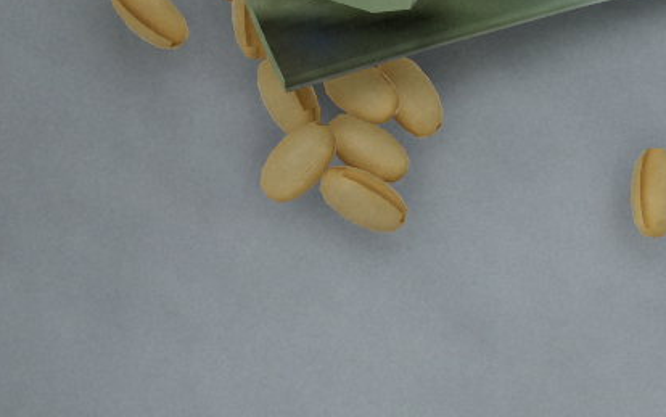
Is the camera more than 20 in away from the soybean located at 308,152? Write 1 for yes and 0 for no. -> 0
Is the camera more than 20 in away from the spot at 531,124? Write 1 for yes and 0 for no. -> 0
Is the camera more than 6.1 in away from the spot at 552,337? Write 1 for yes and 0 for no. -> 1
